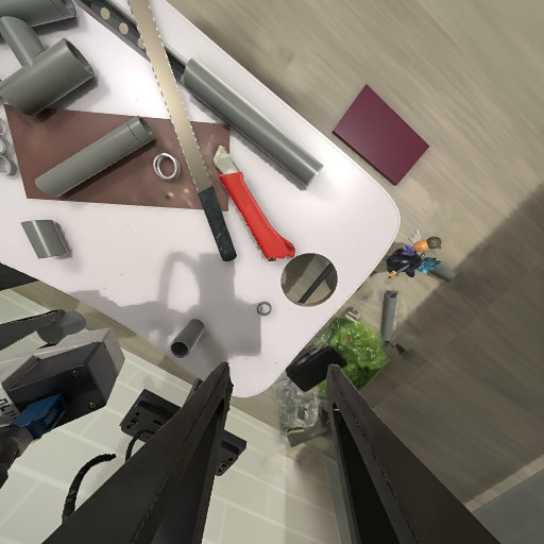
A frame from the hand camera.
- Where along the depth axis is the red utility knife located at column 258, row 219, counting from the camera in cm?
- Approx. 22.1 centimetres.
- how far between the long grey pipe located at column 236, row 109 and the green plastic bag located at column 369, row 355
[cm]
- Approx. 58.7 centimetres.
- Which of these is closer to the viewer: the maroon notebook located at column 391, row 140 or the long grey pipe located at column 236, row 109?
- The long grey pipe.
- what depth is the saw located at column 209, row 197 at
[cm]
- Approx. 22.5 centimetres.
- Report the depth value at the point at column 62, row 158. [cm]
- Approx. 22.0 centimetres.
